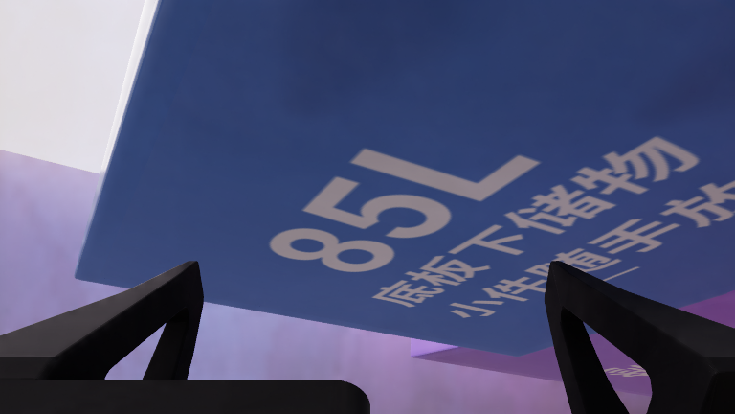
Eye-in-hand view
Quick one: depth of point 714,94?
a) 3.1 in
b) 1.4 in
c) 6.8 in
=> c
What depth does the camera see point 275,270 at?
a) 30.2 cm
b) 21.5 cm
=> a
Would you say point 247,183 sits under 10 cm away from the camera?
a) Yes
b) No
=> b
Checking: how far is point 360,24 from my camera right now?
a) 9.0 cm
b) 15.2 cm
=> b
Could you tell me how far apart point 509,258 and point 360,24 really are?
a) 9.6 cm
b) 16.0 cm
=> b
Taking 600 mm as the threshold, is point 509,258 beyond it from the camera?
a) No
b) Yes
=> a
